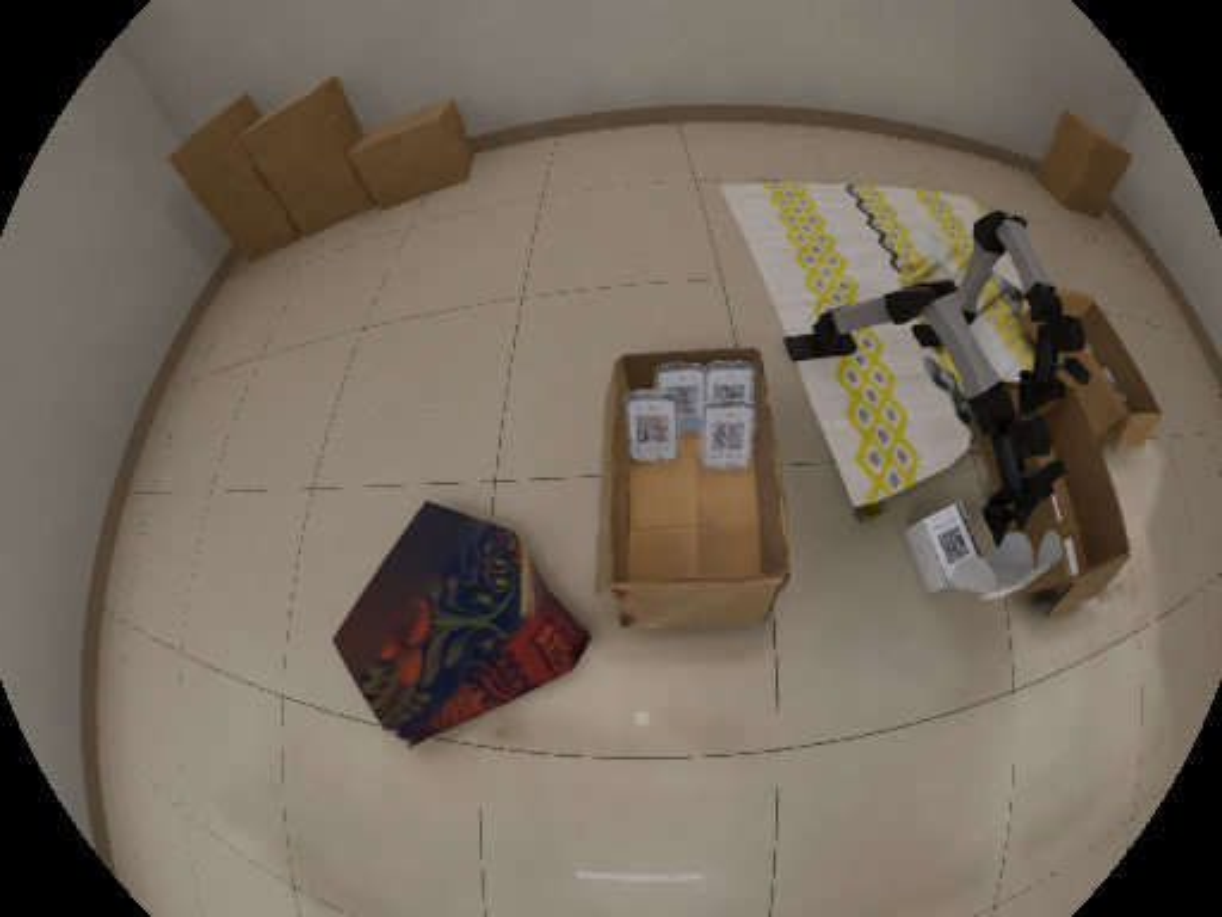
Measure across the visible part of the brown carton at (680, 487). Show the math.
Physical size ≈ 33.8 cm
Edge pixels: (599, 491), (782, 484)
Apparent size = sqrt((782 - 599)^2 + (491 - 484)^2) = 183 px
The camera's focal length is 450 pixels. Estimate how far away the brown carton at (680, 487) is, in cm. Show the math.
Depth = focal length * physical size / apparent size = 450 * 33.8 / 183 = 83.1 cm
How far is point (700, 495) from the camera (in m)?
0.927
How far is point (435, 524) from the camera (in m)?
0.938
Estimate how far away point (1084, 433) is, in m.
0.700
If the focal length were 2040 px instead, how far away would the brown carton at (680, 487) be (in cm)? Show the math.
Depth = focal length * physical size / apparent size = 2040 * 33.8 / 183 = 376.8 cm
